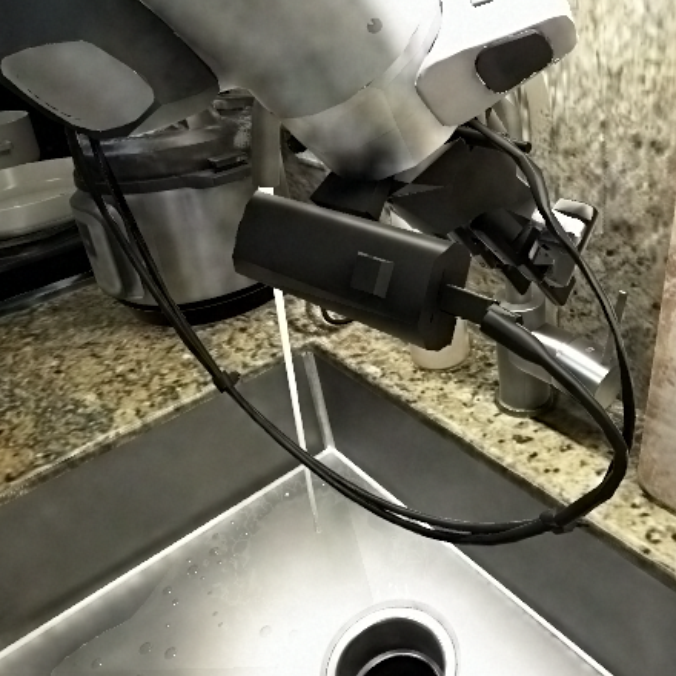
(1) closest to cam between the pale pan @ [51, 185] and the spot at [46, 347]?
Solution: The closer one is the spot at [46, 347].
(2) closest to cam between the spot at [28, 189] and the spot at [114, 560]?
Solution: The closer one is the spot at [114, 560].
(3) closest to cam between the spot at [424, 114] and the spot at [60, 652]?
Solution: The closer one is the spot at [424, 114].
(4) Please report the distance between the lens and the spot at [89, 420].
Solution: Roughly 70.8 centimetres from the viewpoint.
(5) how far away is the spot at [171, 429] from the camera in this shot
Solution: Estimated at 70.6 centimetres.
